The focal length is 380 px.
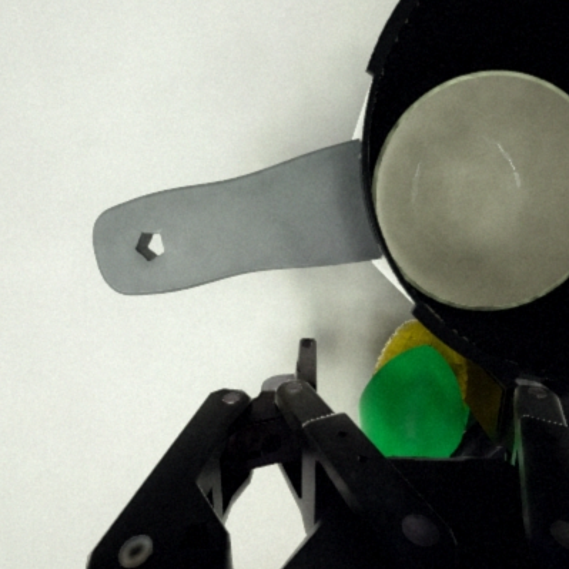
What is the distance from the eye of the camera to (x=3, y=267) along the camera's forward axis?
0.18m

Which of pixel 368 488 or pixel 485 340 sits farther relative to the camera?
pixel 485 340

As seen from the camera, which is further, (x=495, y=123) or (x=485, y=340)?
(x=495, y=123)

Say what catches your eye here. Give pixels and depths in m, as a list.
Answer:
- cream bowl (462, 176): 0.155 m

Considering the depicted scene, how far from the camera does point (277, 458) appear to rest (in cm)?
11.8

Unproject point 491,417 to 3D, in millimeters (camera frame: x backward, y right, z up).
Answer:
(-130, 71, -45)

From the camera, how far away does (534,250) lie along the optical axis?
145mm

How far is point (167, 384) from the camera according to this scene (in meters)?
0.19

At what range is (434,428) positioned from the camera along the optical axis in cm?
13.4

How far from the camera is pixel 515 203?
15.3cm

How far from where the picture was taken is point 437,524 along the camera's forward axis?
6.8cm

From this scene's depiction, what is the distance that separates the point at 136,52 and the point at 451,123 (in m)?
0.14

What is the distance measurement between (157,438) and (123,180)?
123 millimetres

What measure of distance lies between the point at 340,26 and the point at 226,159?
75mm

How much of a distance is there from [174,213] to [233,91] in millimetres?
93

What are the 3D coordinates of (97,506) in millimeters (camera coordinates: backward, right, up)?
(-201, -92, -109)

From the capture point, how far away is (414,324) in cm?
14.9

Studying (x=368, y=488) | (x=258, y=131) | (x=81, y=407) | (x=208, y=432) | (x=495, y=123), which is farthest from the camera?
(x=81, y=407)
